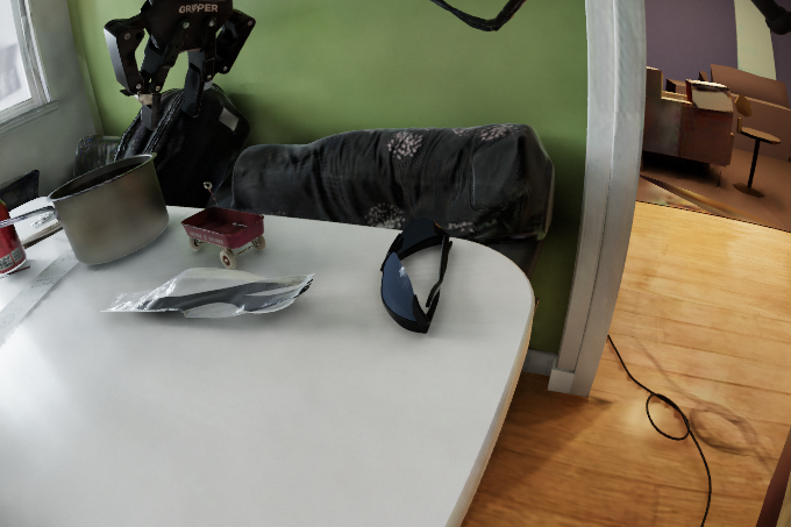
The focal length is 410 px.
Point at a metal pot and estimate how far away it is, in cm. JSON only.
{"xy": [97, 232], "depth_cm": 43.7}
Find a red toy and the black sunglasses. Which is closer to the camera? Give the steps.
Red toy: pixel (212, 221), depth ≈ 45.3 cm
Black sunglasses: pixel (432, 233), depth ≈ 38.1 cm
Compare the depths: 38.1 < 45.3
Closer to the camera: black sunglasses
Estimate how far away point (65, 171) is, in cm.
169.7
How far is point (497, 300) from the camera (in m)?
0.302
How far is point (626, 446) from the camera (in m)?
0.833
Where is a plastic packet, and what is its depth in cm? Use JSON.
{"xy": [221, 286], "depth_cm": 32.1}
